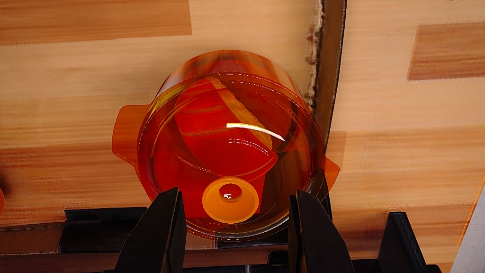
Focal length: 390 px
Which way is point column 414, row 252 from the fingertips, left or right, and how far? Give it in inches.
right 4.0
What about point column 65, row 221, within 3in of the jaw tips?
No
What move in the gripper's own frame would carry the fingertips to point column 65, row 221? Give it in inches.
left 4.4 / down 2.8 / forward 2.7
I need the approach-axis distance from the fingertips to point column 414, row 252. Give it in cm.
4.2
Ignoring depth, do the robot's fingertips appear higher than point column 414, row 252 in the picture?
Yes
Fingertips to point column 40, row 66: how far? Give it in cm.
12.1
